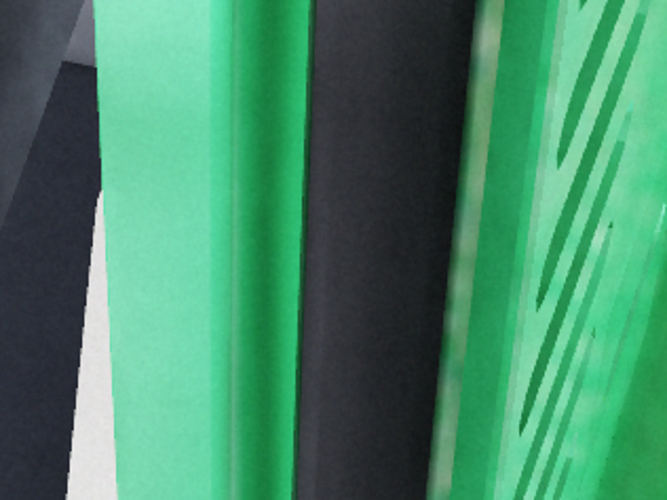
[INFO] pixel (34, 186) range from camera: 1.297 m
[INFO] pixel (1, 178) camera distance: 0.764 m
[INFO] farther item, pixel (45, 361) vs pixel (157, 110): pixel (45, 361)
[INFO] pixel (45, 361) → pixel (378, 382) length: 1.101 m
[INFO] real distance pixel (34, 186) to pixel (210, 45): 1.199 m
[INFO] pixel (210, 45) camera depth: 0.108 m
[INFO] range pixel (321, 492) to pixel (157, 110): 0.031 m
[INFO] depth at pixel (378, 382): 0.127 m
